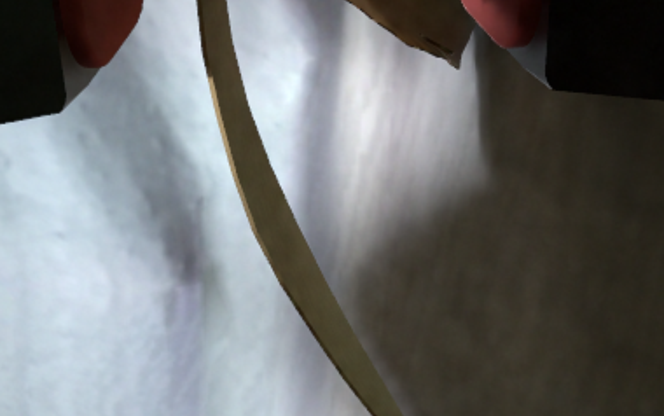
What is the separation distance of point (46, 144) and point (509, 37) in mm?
105

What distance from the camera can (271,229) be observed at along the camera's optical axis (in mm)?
157

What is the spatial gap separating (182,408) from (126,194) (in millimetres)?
49

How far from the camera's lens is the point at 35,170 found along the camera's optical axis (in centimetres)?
21.2

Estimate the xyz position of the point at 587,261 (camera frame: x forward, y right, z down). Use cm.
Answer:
(20.7, 4.6, 1.0)

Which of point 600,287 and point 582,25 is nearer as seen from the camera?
point 582,25

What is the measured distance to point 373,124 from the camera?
20.7 centimetres

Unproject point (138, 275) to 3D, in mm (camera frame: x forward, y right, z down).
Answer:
(214, -37, 13)

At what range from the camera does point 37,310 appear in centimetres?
22.5

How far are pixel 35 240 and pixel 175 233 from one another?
0.028 m

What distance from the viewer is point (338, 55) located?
0.663 feet

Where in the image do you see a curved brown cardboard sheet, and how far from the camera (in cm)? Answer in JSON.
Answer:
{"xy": [290, 254], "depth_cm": 16.4}

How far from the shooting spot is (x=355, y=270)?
217 millimetres

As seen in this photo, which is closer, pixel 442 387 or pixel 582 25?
pixel 582 25

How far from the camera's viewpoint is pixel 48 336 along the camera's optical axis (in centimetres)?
22.8

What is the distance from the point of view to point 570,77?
131mm

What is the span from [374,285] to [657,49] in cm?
10.1

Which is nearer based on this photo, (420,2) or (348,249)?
(420,2)
